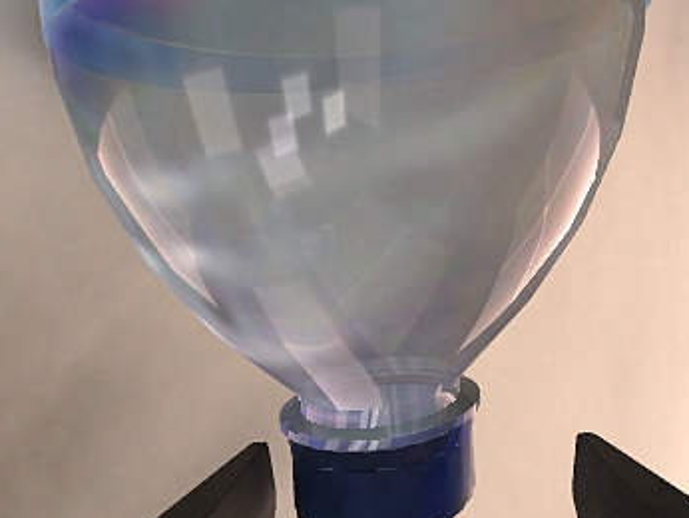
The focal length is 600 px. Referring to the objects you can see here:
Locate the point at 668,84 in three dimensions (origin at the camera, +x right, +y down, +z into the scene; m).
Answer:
(0.367, -0.196, 0.662)

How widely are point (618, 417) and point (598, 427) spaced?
0.067m

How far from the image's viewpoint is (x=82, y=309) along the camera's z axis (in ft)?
0.351

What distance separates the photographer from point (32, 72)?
0.101m

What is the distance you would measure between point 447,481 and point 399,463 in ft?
0.034

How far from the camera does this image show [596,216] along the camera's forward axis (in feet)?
1.313

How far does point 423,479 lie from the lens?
92 mm

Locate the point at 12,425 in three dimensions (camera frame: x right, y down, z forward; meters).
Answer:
(-0.052, 0.026, 0.098)

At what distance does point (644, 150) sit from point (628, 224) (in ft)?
0.329

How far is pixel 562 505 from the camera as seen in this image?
0.341 metres

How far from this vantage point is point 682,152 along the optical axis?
77.0 centimetres

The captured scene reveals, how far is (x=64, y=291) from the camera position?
10.5cm

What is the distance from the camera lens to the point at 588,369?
0.387 meters

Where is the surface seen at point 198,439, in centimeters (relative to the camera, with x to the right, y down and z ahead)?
(-3.0, 3.8, 12.7)

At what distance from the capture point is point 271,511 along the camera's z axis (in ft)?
0.362
